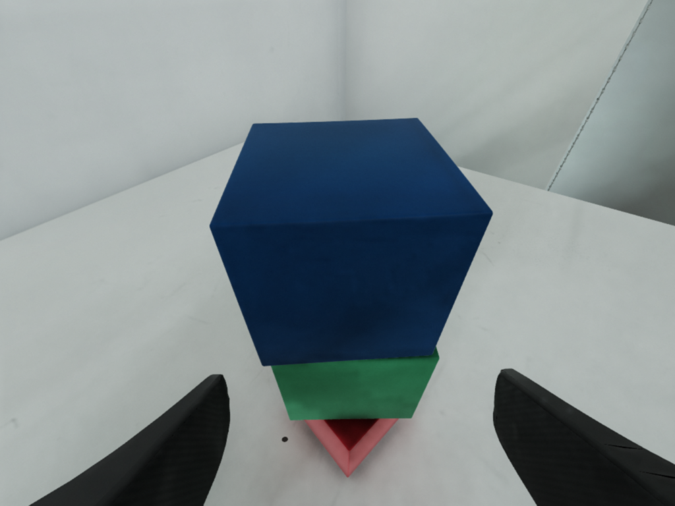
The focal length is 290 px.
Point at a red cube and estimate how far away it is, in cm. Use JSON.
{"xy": [336, 440], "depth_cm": 11.8}
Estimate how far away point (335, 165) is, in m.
0.065
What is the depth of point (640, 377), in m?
0.179
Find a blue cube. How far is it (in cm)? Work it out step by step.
Position in the image: (293, 206)
Opposite edges: (216, 246), (483, 237)
Size in the image = sqrt((483 - 216)^2 + (246 - 237)^2) = 267 px
Real size ≈ 4.9 cm
Depth = focal length * real size / size in the image = 290 * 4.9 / 267 = 5.3 cm
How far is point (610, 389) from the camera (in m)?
0.174
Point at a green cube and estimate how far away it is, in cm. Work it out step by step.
Position in the image: (314, 385)
Opposite edges: (282, 398), (429, 381)
Size in the image = sqrt((429 - 282)^2 + (398 - 381)^2) = 148 px
Real size ≈ 5.0 cm
Depth = focal length * real size / size in the image = 290 * 5.0 / 148 = 9.8 cm
